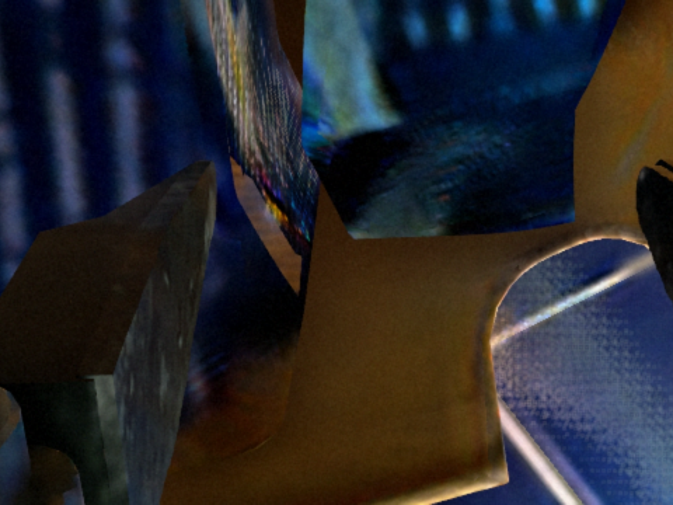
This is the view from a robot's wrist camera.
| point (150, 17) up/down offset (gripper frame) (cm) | up by 1.7 |
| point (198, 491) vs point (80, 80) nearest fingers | point (80, 80) |
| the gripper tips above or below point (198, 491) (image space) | above |
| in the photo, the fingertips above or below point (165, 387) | above |
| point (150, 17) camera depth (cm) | 14.4 |
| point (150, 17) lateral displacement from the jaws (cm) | left by 3.8 |
